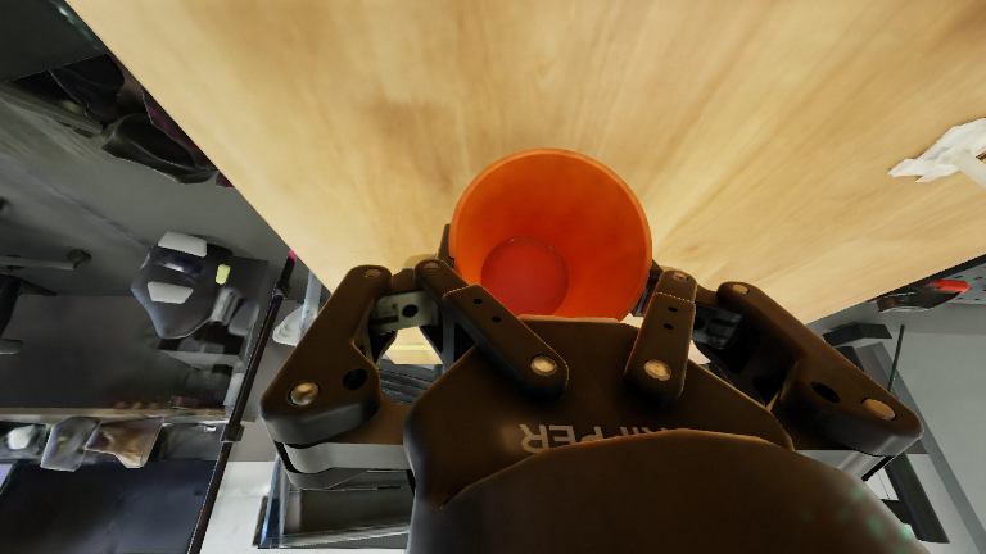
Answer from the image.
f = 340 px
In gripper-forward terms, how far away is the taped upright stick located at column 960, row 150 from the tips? 0.038 m
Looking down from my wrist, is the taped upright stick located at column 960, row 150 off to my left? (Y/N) N
